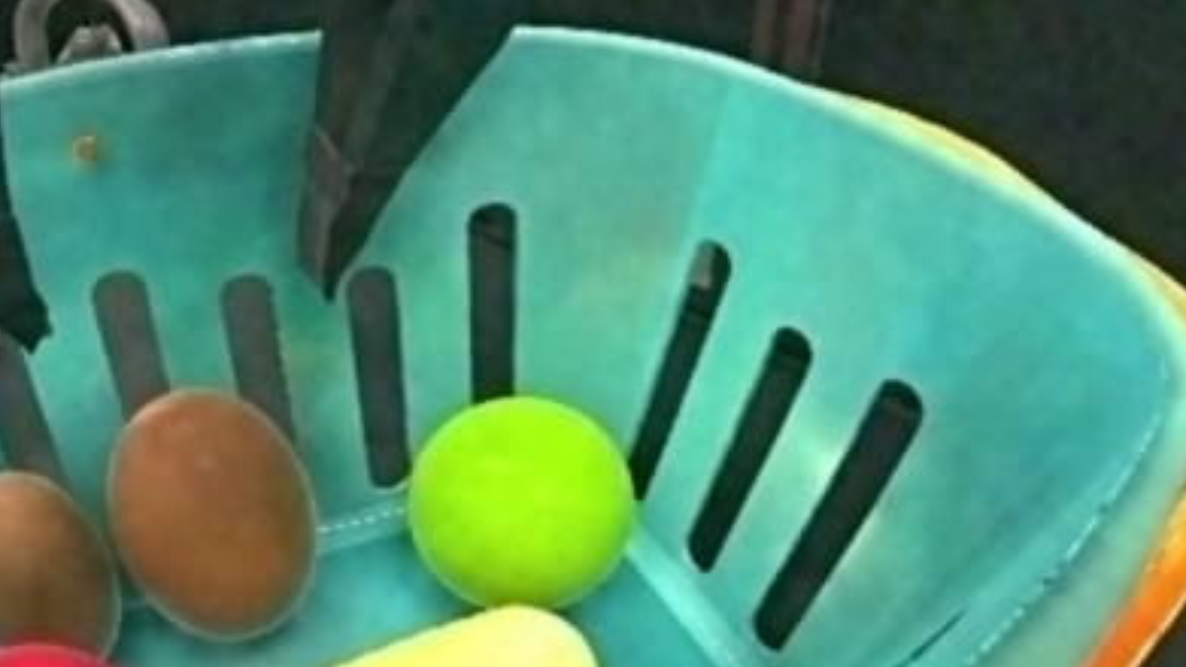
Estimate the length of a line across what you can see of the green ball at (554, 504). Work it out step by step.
True size ≈ 5.2 cm
Edges: (410, 504), (633, 504)
Apparent size = 633 − 410 = 223 px
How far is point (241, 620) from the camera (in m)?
0.154
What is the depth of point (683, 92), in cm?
19.3
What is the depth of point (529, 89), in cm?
19.8
